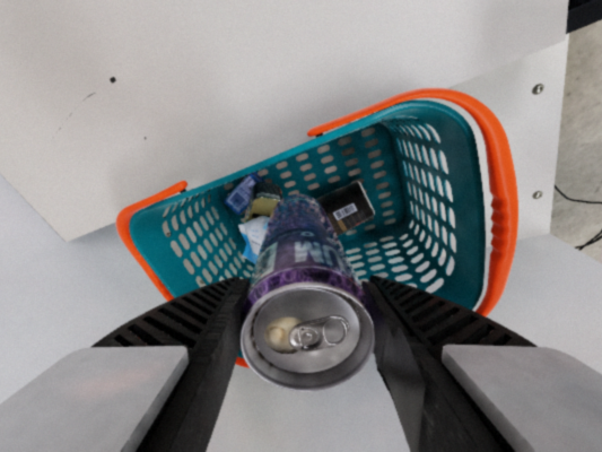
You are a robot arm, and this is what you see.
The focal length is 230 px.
The camera depth at the teal basket at 140,227 is 0.26 m.
From the lens, the small blue container at 241,196 is about 0.41 m away.
The spot at pixel 110,183 is at a depth of 0.28 m.
The estimated depth of the purple drink can at 299,303 from the camera is 0.09 m.
The camera's distance to the spot at pixel 38,231 comes out to 0.31 m.
The spot at pixel 355,241 lies at roughly 0.44 m from the camera.
The picture puts the spot at pixel 559,224 at a depth of 1.07 m.
